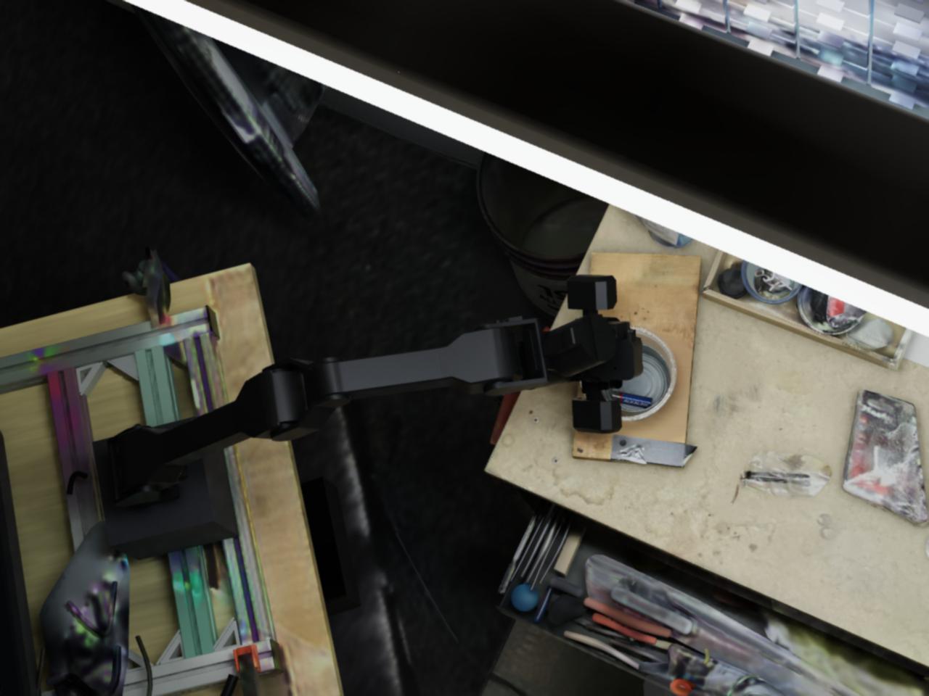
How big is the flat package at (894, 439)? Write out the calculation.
Actual size: about 13.5 cm
Opposite edges: (883, 508), (901, 399)
Size in pixels = sqrt((901 - 883)^2 + (508 - 399)^2) = 110 px
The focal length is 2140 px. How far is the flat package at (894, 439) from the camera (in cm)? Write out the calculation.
Depth = focal length * actual size / size in pixels = 2140 * 13.5 / 110 = 262.6 cm
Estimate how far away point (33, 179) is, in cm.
387.2
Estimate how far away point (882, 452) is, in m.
2.56
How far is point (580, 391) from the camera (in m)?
2.65
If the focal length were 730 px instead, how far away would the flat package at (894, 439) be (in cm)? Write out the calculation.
Depth = focal length * actual size / size in pixels = 730 * 13.5 / 110 = 89.6 cm
